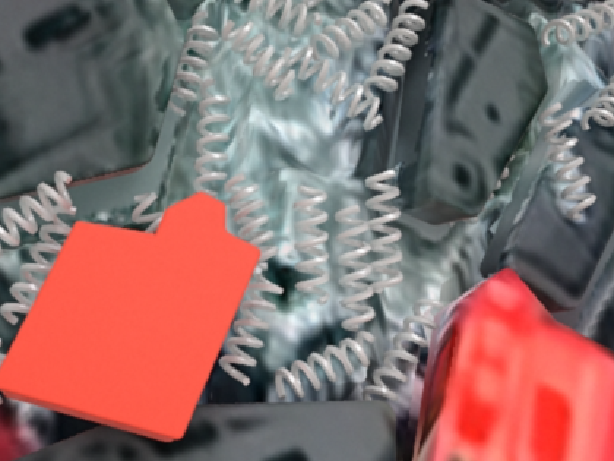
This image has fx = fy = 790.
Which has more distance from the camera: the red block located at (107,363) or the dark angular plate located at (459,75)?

The dark angular plate is farther.

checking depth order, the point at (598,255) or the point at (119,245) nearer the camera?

The point at (119,245), by the look of it.

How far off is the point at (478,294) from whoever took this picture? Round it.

Approximately 0.16 m.

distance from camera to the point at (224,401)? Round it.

About 0.15 m.

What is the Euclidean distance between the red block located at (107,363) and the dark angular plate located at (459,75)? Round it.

Roughly 0.09 m.

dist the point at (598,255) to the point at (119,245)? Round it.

That's roughly 0.11 m.

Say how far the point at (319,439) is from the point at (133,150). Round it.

0.06 m

